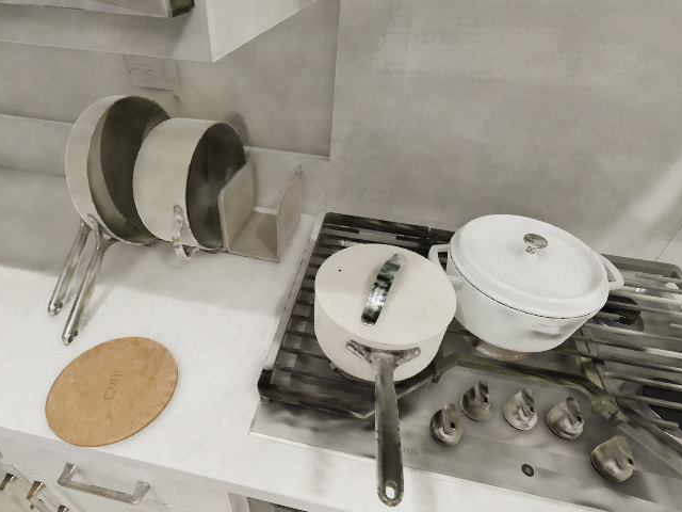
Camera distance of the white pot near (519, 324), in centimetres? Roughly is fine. 59 cm.
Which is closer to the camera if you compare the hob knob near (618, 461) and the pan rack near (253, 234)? The hob knob.
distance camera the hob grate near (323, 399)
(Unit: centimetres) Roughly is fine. 55 cm.
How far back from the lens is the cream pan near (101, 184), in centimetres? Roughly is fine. 76 cm.
